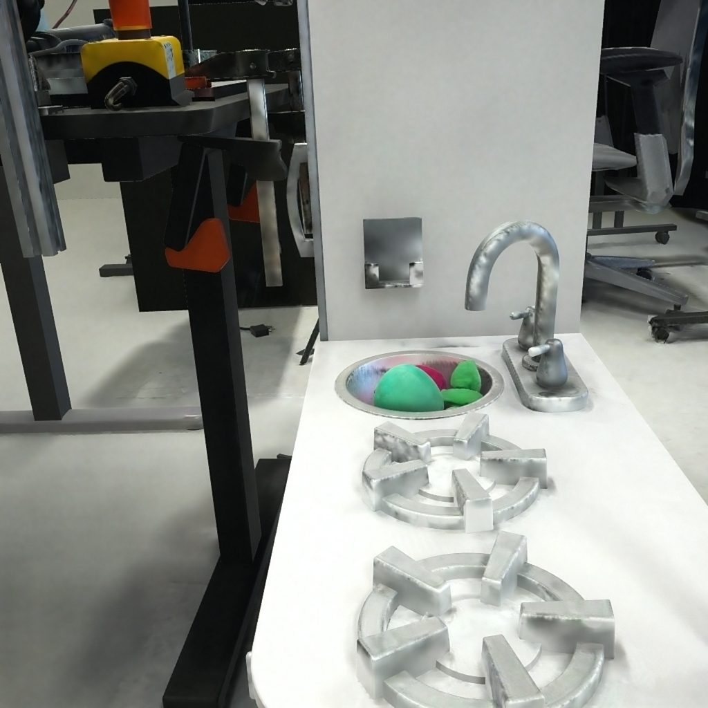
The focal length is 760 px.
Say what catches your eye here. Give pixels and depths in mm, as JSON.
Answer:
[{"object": "toy tap knob", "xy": [553, 375], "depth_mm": 683}]

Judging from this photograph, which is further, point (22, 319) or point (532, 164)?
point (22, 319)

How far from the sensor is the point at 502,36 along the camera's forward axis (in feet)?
2.458

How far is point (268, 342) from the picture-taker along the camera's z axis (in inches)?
85.21

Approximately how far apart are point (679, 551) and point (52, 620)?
0.940 m

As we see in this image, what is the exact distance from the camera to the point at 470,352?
2.685ft

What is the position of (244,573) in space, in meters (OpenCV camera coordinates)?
(-0.162, 0.325, 1.132)

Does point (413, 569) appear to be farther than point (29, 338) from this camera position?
No

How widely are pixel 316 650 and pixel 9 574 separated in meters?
0.979

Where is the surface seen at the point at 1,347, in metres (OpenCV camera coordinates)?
(-1.028, -0.019, 2.223)

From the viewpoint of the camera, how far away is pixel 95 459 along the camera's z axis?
1.565 m

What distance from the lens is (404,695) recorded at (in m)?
0.373

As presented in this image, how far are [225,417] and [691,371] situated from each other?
4.167 feet

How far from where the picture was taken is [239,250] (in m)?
2.406

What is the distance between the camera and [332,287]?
849 mm

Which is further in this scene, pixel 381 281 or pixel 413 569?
pixel 381 281

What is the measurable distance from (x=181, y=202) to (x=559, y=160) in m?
0.410

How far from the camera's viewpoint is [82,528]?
1332 mm
